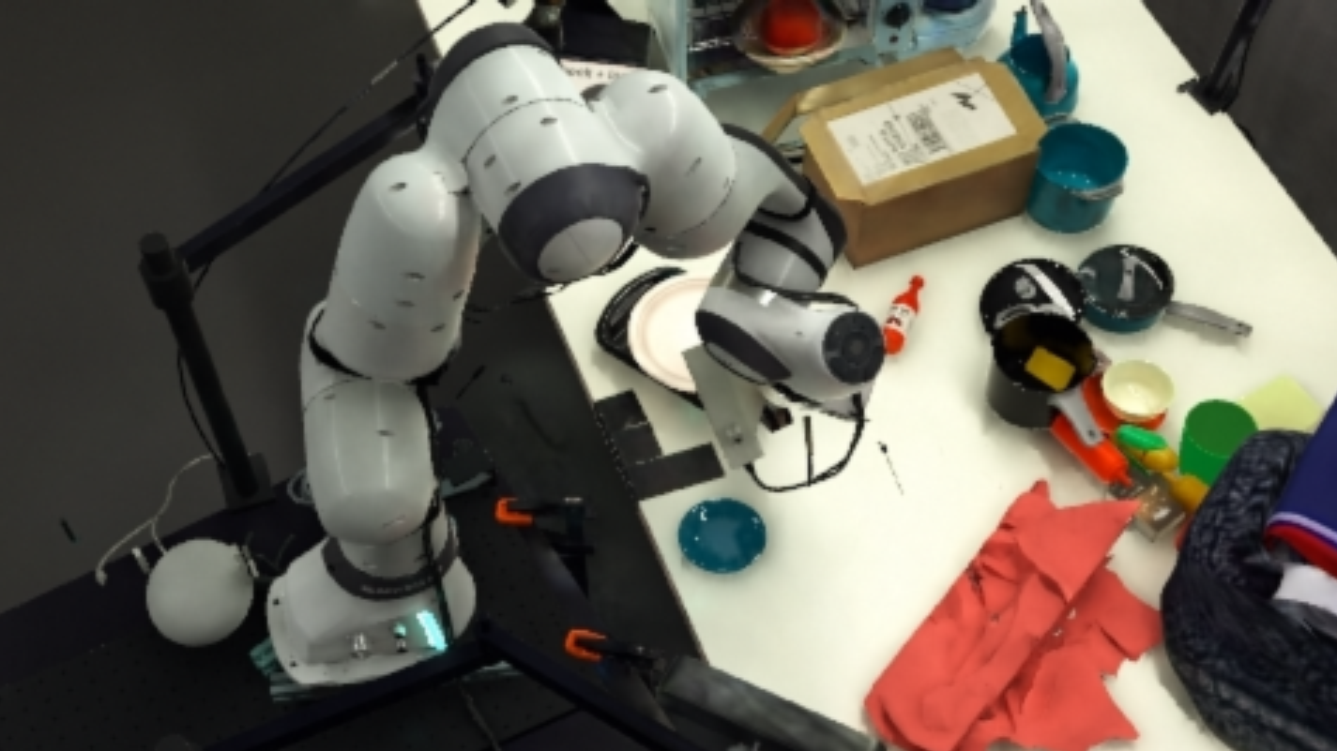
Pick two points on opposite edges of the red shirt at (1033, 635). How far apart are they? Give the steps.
Real size ≈ 20.2 cm
Edges: (957, 577), (1111, 696)
Apparent size = √((1111 − 957)² + (696 − 577)²) = 195 px
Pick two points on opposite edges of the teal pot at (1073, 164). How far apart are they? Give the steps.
Real size ≈ 13.7 cm
Edges: (1067, 233), (1088, 124)
Apparent size = √((1088 − 1067)² + (233 − 124)²) = 111 px
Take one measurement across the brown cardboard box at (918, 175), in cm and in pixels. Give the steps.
Real size ≈ 23.3 cm
Edges: (883, 67), (940, 241)
Apparent size = √((940 − 883)² + (241 − 67)²) = 183 px
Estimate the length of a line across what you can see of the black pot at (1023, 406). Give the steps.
Real size ≈ 13.2 cm
Edges: (1035, 429), (1066, 318)
Apparent size = √((1066 − 1035)² + (429 − 318)²) = 115 px
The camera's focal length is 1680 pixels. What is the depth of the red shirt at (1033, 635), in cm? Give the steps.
Distance from the camera = focal length × real size / apparent size = 1680 × 20.2 / 195 = 174.0 cm
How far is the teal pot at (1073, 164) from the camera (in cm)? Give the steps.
Distance from the camera = focal length × real size / apparent size = 1680 × 13.7 / 111 = 207.4 cm
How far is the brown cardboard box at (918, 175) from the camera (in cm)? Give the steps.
Distance from the camera = focal length × real size / apparent size = 1680 × 23.3 / 183 = 213.9 cm
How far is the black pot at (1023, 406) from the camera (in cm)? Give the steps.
Distance from the camera = focal length × real size / apparent size = 1680 × 13.2 / 115 = 192.8 cm
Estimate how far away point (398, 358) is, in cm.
137.4
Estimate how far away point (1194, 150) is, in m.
2.135
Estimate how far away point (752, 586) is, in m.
1.852
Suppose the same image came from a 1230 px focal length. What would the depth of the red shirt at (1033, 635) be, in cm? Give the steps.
Distance from the camera = focal length × real size / apparent size = 1230 × 20.2 / 195 = 127.4 cm
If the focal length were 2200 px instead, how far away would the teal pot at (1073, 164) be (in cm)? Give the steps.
Distance from the camera = focal length × real size / apparent size = 2200 × 13.7 / 111 = 271.5 cm
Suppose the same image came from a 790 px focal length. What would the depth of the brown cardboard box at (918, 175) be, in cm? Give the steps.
Distance from the camera = focal length × real size / apparent size = 790 × 23.3 / 183 = 100.6 cm
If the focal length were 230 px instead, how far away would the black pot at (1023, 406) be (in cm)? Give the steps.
Distance from the camera = focal length × real size / apparent size = 230 × 13.2 / 115 = 26.4 cm
